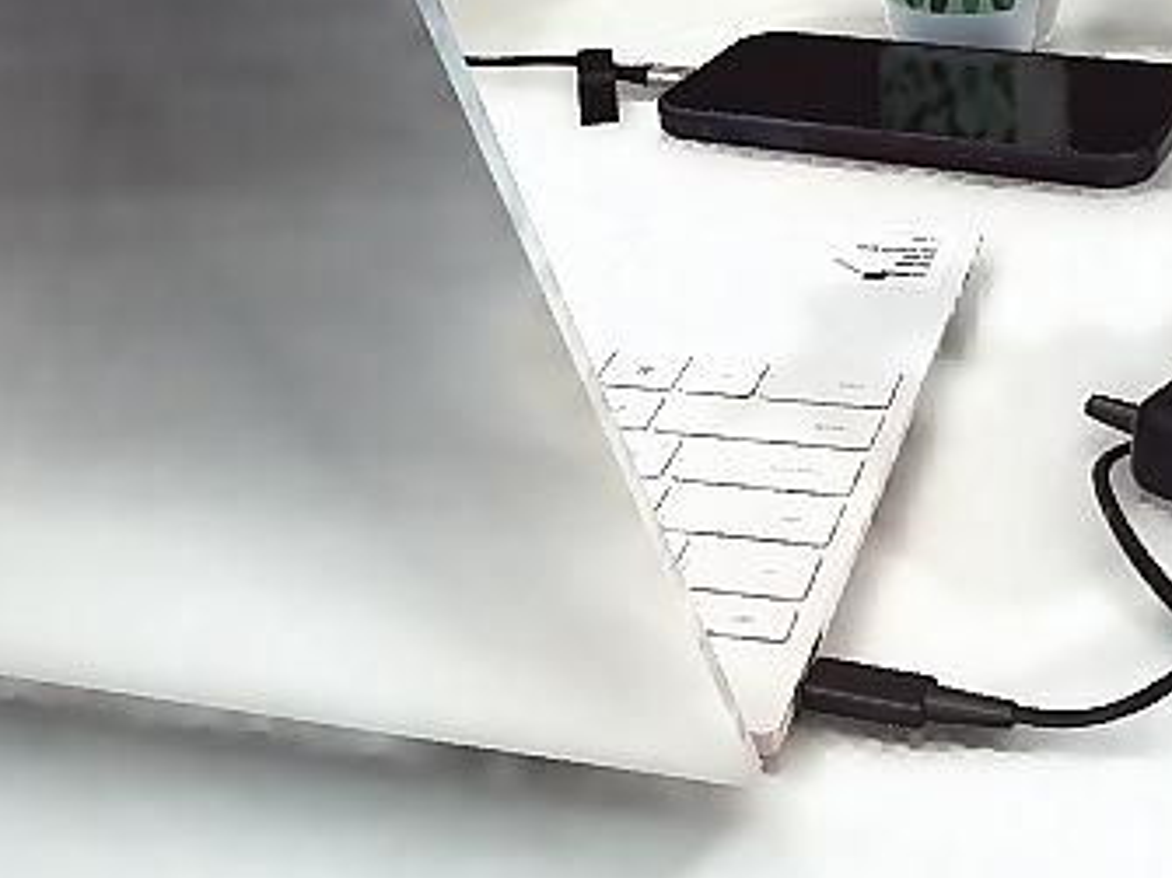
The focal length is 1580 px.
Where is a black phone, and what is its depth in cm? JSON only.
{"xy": [991, 131], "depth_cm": 47.3}
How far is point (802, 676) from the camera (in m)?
0.278
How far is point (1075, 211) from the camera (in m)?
0.449
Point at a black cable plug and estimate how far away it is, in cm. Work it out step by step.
Position in the image: (851, 690)
Edges: (804, 681), (1014, 718)
Size in pixels = sqrt((1014 - 804)^2 + (718 - 681)^2) = 213 px
True size: about 3.6 cm
Distance = focal length * true size / size in pixels = 1580 * 3.6 / 213 = 26.7 cm
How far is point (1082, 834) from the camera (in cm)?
25.5
